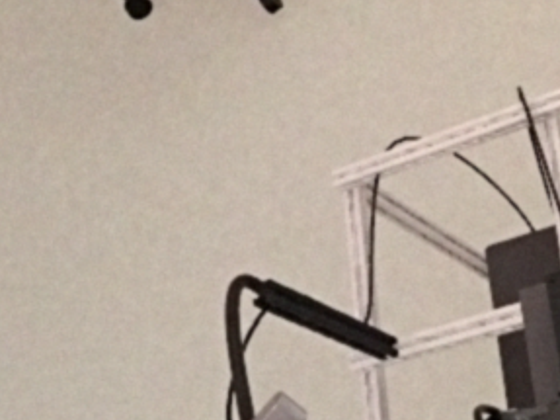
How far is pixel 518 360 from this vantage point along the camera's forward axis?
4.697ft

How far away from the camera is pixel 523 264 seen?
57.76 inches

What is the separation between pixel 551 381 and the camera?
3.695ft

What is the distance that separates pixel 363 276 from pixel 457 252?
0.269 m

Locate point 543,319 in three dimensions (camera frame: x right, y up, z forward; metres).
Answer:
(0.249, -0.104, 1.151)

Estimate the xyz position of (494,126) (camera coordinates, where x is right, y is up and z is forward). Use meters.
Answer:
(0.221, 0.087, 1.258)

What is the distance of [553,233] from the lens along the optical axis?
1.457 m

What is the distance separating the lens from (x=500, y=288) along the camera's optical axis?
1476mm

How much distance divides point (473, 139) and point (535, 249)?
24.8cm

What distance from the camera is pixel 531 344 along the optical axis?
3.772 ft

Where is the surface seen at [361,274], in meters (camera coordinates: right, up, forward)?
(0.088, -0.069, 1.321)

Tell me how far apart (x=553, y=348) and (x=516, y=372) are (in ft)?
0.984

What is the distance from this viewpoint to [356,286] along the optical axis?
1.321 metres

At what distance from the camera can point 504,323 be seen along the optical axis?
1.180 meters

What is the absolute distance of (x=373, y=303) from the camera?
1316mm

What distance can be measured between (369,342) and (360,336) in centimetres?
1.8
